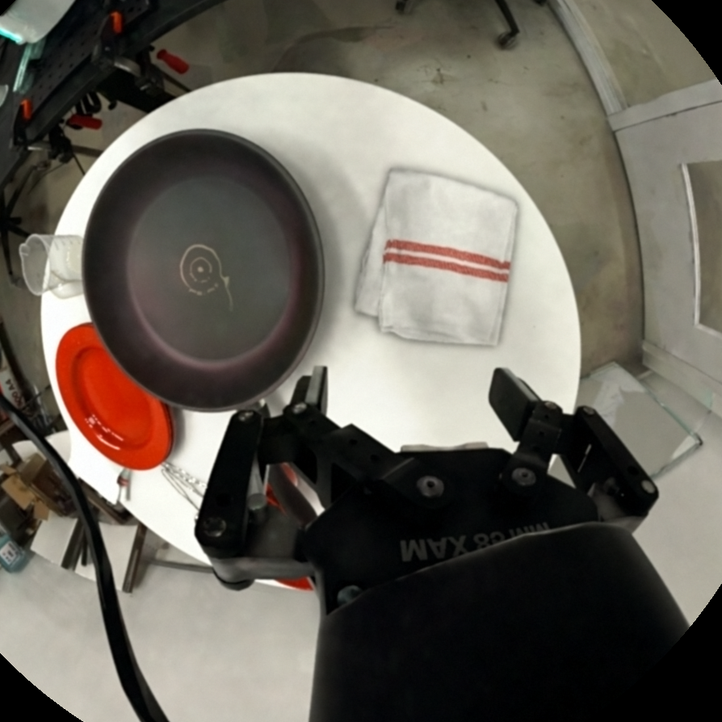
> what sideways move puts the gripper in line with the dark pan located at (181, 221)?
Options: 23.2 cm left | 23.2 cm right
23.2 cm left
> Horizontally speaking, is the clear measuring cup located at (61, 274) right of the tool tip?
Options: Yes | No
No
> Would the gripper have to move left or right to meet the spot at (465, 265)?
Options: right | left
right
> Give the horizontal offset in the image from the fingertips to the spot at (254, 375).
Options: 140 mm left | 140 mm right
140 mm left
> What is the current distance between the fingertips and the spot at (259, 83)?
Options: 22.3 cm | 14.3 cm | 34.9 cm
34.9 cm
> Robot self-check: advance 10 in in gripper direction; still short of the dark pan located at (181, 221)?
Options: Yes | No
No
